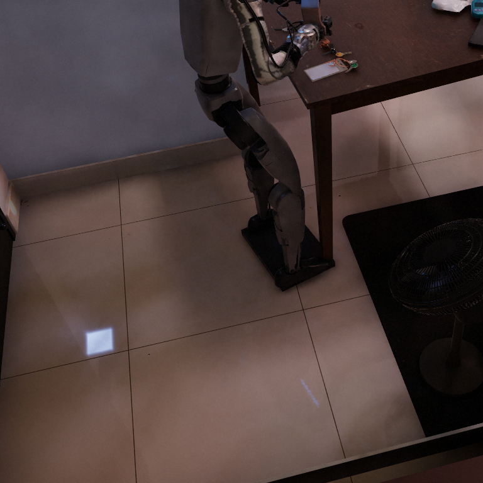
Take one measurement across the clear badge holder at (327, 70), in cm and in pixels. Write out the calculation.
Physical span ≈ 15.2 cm
Edge pixels: (306, 74), (356, 61)
Span in the image = √((356 - 306)² + (74 - 61)²) = 52 px
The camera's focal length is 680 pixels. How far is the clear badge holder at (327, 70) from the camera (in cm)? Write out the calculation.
Distance = focal length × physical span / span in the image = 680 × 15.2 / 52 = 198.8 cm
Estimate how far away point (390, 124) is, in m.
3.00
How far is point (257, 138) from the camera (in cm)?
194.4
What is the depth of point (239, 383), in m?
2.16
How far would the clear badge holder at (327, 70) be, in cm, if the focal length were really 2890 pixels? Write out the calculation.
Distance = focal length × physical span / span in the image = 2890 × 15.2 / 52 = 844.8 cm
